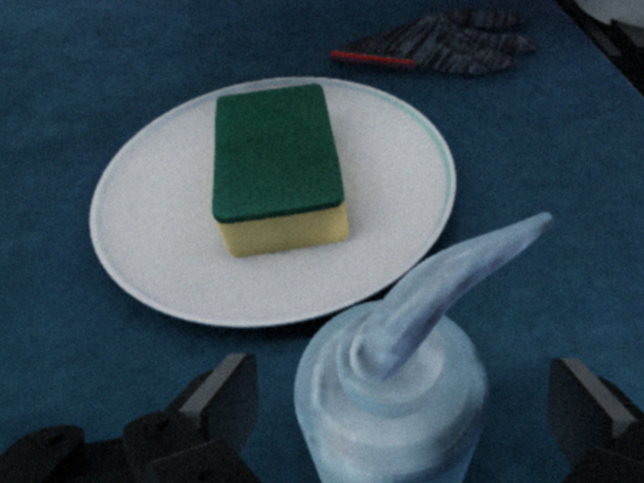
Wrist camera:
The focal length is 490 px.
### Quick one: depth of the point at (x=72, y=384) (cm)?
23.4cm

### Quick one: depth of the point at (x=135, y=353) (cm)?
24.0cm

### Quick one: depth of the point at (x=562, y=284) (cm)?
23.4cm

### Quick one: depth of the point at (x=39, y=463) (cm)?
9.4cm

